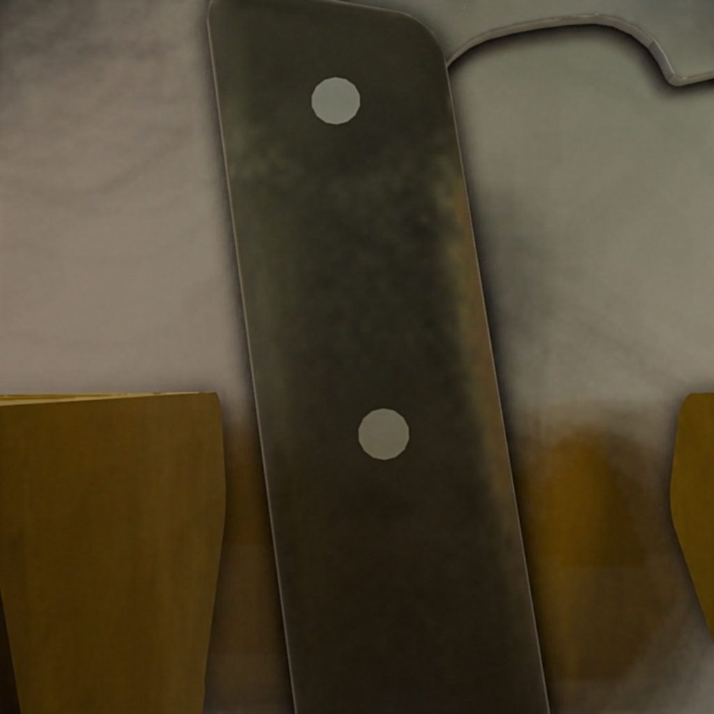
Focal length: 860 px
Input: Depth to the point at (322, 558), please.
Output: around 92 mm
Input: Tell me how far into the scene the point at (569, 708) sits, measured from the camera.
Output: around 107 mm
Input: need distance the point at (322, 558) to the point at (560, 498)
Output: around 34 mm
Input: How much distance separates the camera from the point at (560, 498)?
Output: around 109 mm
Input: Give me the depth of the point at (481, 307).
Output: around 98 mm
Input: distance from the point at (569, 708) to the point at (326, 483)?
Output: around 44 mm
